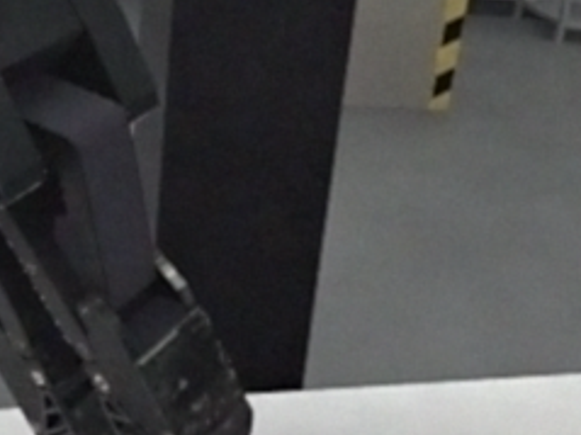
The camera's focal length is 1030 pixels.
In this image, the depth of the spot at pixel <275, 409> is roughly 52.1 centimeters.
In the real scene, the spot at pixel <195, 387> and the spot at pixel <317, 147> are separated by 59.7 centimeters, point to point.
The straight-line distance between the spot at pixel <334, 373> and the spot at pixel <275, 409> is 152.3 centimeters.
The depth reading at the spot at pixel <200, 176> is 85.8 centimeters.
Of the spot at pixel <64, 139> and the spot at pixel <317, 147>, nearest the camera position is the spot at pixel <64, 139>.
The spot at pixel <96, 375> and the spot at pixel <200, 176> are 57.4 centimeters apart.
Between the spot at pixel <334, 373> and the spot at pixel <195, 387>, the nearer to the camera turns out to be the spot at pixel <195, 387>.
